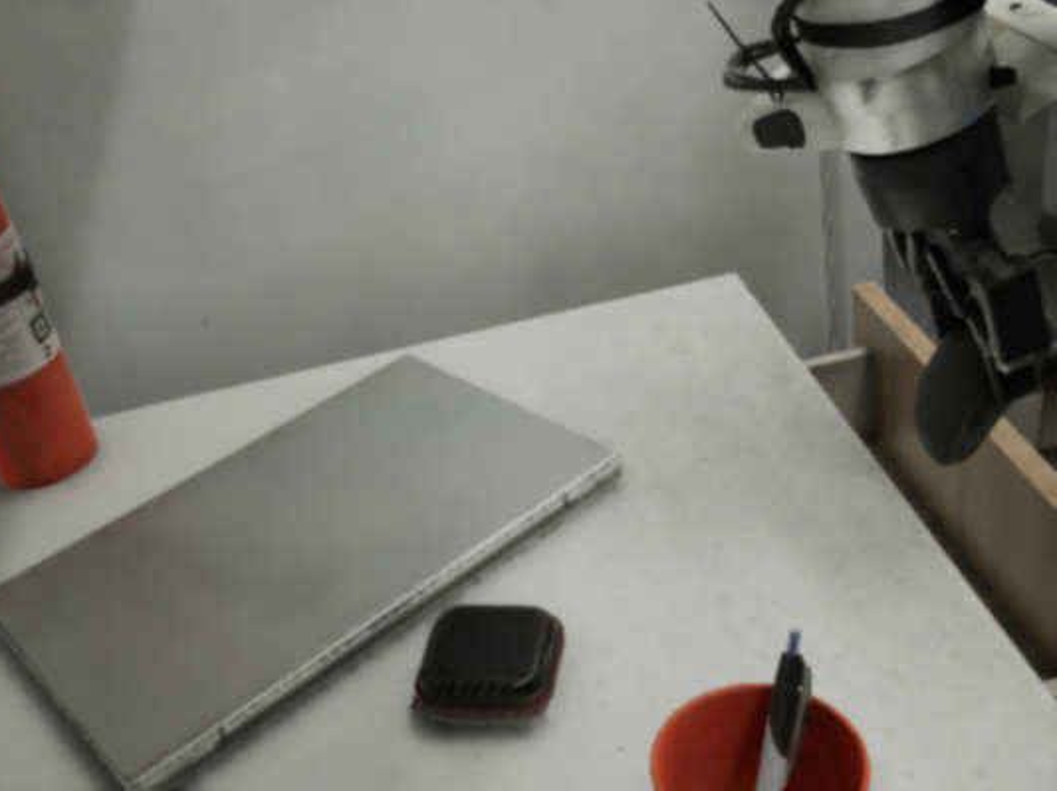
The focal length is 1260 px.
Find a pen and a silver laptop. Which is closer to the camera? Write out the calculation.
Pen: at (772, 768), depth ≈ 50.4 cm
Silver laptop: at (413, 443), depth ≈ 86.3 cm
Comparison: 50.4 < 86.3
Answer: pen
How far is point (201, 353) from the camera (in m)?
1.082
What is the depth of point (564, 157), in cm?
102.8
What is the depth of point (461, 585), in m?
0.750
